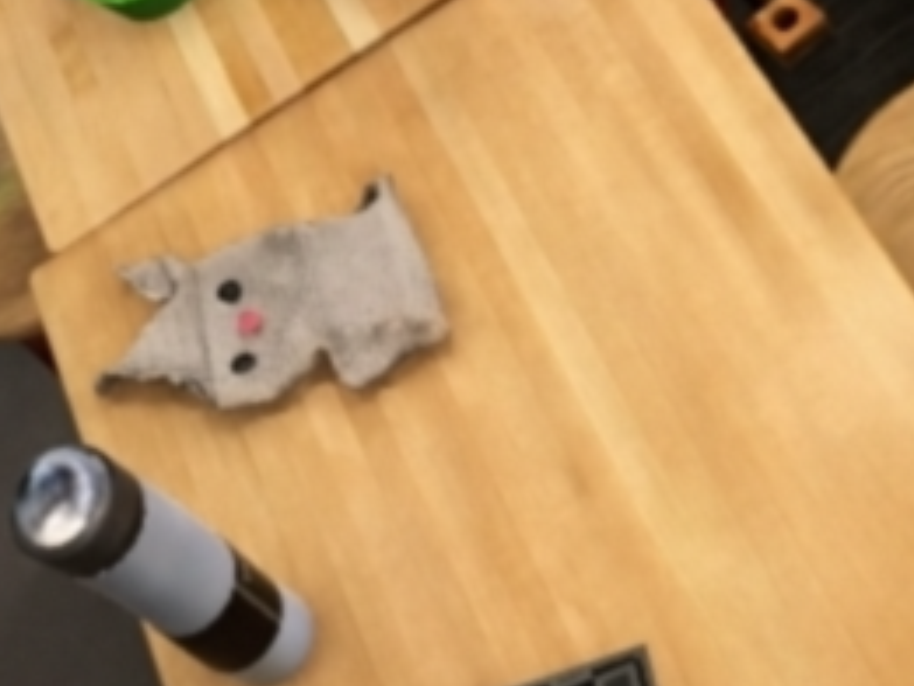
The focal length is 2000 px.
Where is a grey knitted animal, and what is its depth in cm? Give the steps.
Position in the image: (327, 271)
Endpoints: (94, 378), (427, 262)
Span in pixels = √((427 − 94)² + (378 − 262)²) = 353 px
Physical span ≈ 28.1 cm
Depth = focal length × physical span / span in pixels = 2000 × 28.1 / 353 = 159.2 cm
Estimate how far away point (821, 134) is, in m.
2.66
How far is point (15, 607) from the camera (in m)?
2.75
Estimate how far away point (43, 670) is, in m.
2.69
